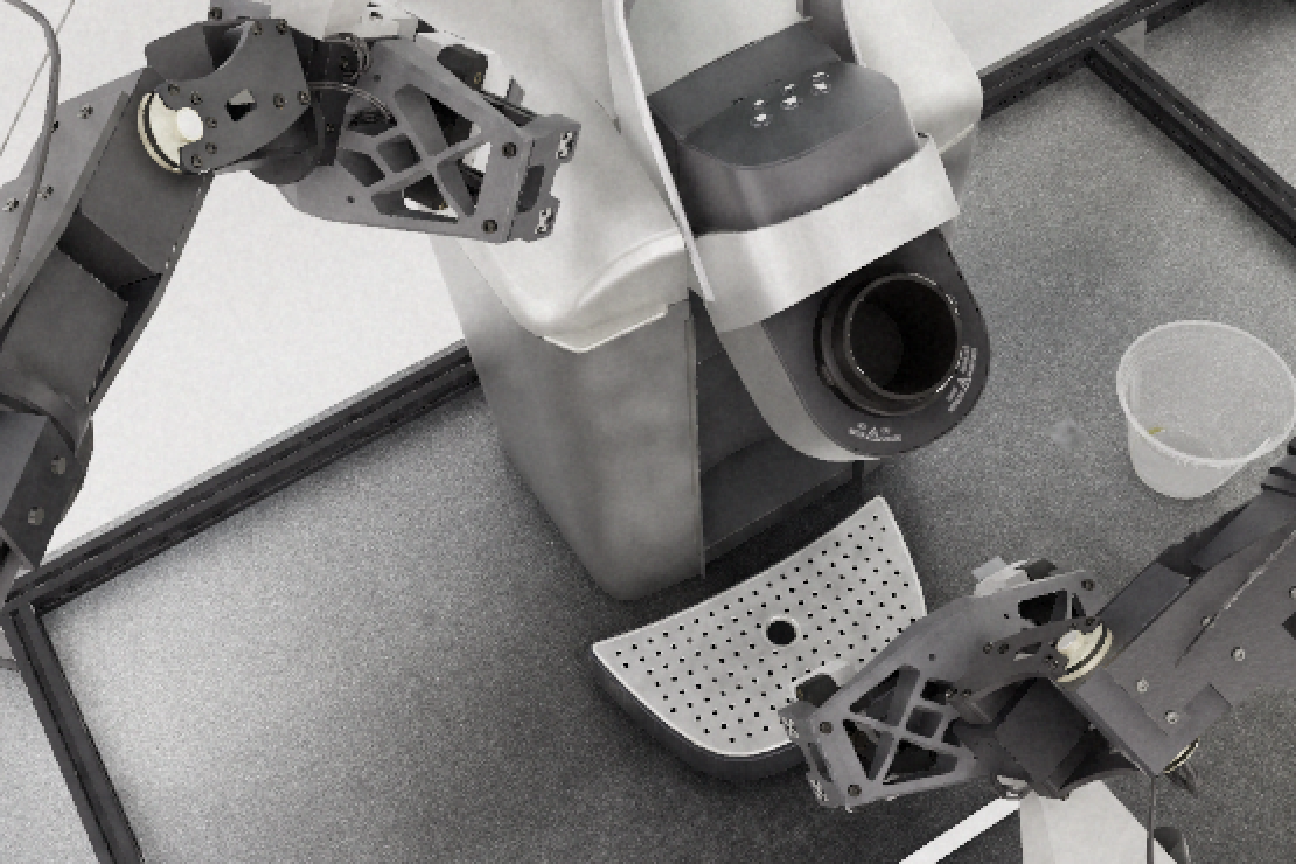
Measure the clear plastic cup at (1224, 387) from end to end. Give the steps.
Physical size ≈ 9.4 cm
Endpoints: (1127, 437), (1282, 359)
Size in the image = √((1282 − 1127)² + (437 − 359)²) = 174 px
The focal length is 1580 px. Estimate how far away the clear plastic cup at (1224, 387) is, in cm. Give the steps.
Distance = focal length × physical size ÷ size in the image = 1580 × 9.4 ÷ 174 = 85.4 cm
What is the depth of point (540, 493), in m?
0.94
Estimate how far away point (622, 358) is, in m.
0.72
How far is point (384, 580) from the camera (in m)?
0.94
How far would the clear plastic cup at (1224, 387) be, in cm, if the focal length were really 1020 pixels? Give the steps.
Distance = focal length × physical size ÷ size in the image = 1020 × 9.4 ÷ 174 = 55.1 cm
